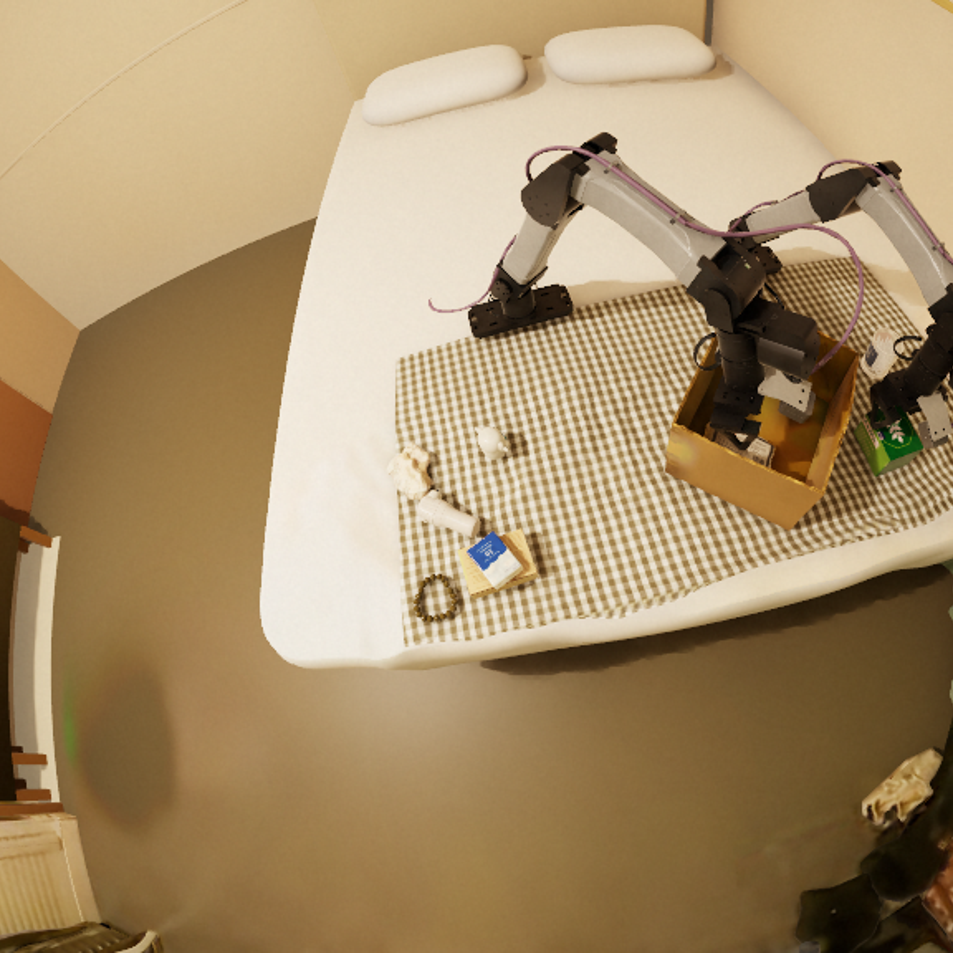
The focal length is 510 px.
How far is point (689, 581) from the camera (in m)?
0.733
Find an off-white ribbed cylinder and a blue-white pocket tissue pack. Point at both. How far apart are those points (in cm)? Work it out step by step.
Off-white ribbed cylinder: at (442, 512), depth ≈ 79.7 cm
Blue-white pocket tissue pack: at (500, 555), depth ≈ 74.4 cm
Gap across the image ≈ 11.3 cm
Depth gap = 79.7 − 74.4 = 5.3 cm
Distance = √(gap across the image² + depth gap²) = √(11.3² + 5.3²) = 12.5 cm
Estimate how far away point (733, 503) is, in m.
0.785
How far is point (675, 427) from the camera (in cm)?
68.7
